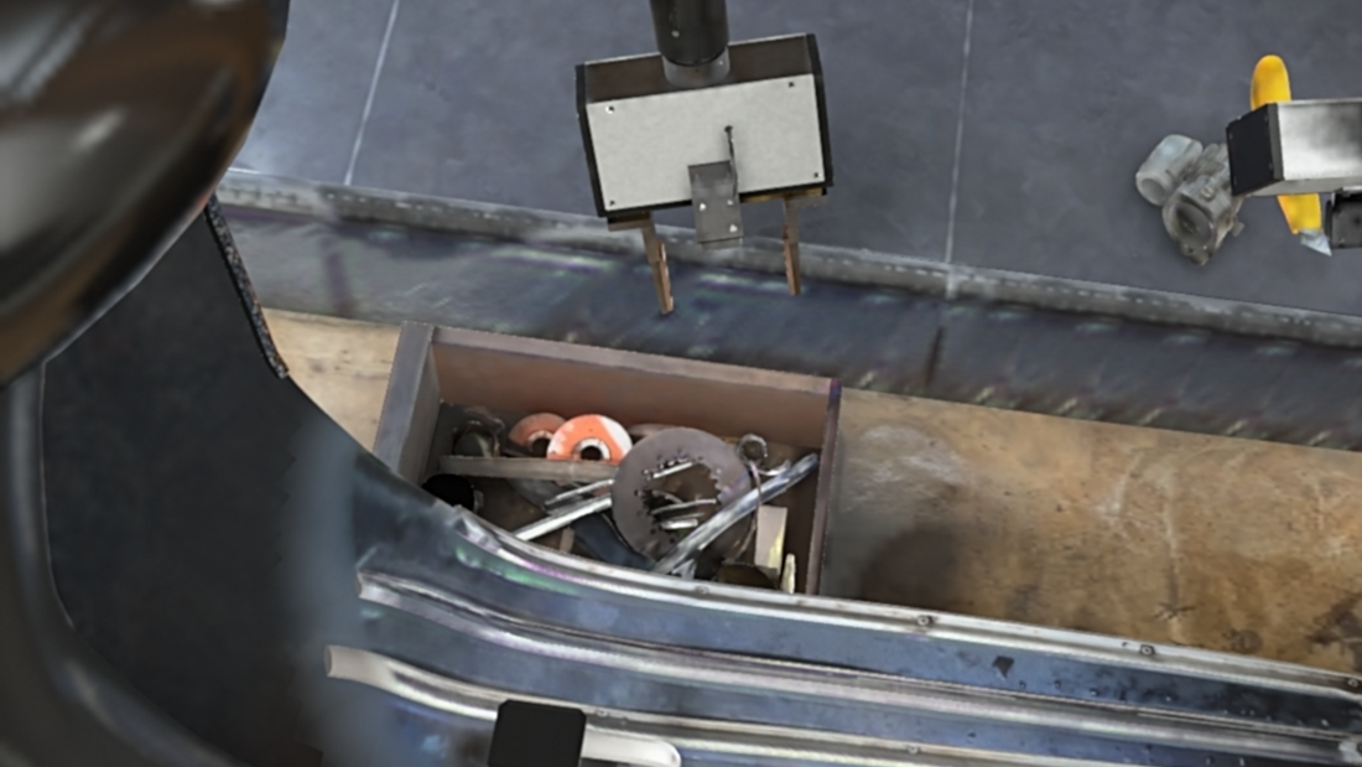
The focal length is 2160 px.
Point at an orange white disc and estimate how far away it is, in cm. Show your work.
Location: (594, 429)
Edge pixels: (553, 434), (631, 441)
Size in the image = √((631 - 553)² + (441 - 434)²) = 78 px
Physical size ≈ 5.4 cm
Distance from the camera = focal length × physical size / size in the image = 2160 × 5.4 / 78 = 149.5 cm
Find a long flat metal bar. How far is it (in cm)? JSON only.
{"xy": [519, 467], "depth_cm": 149.2}
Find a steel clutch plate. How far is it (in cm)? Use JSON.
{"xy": [660, 542], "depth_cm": 147.6}
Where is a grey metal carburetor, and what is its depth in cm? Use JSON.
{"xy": [1205, 221], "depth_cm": 144.6}
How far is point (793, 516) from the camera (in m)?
1.503
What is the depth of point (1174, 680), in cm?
121.7
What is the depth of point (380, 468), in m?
1.117
